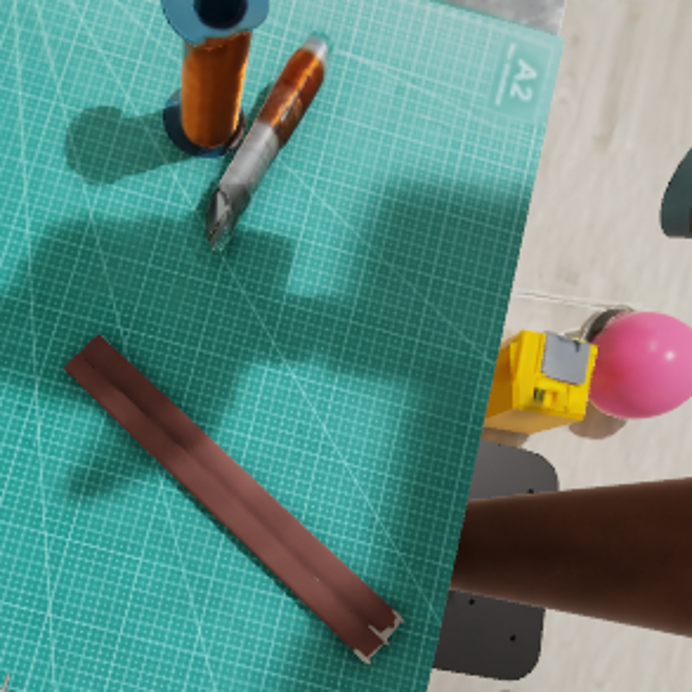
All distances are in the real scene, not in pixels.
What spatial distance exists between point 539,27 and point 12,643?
606mm

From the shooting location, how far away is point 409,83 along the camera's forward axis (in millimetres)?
451

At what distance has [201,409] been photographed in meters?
0.29

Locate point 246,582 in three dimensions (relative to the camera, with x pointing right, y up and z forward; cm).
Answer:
(-5.8, -15.2, 25.6)

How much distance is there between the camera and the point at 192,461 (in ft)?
0.87

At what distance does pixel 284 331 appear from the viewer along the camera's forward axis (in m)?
0.34

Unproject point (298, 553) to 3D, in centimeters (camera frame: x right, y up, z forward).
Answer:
(-2.6, -13.5, 27.2)

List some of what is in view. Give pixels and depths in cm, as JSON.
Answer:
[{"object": "copper wire spool", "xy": [201, 12], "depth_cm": 33.0}, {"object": "copper grey cylinder", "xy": [301, 83], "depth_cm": 37.9}, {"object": "reddish-brown strip", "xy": [282, 530], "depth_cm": 27.4}]

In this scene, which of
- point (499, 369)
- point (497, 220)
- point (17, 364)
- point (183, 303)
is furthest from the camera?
point (499, 369)

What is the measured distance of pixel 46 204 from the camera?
0.31 meters

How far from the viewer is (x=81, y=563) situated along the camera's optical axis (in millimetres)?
220

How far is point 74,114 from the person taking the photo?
0.34 m

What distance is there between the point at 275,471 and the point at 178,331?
0.385 ft

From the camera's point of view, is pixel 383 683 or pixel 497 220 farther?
pixel 497 220

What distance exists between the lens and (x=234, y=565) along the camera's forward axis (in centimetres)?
25.8

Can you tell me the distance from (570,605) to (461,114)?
1.682 ft

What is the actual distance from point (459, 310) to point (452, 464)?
0.11 meters
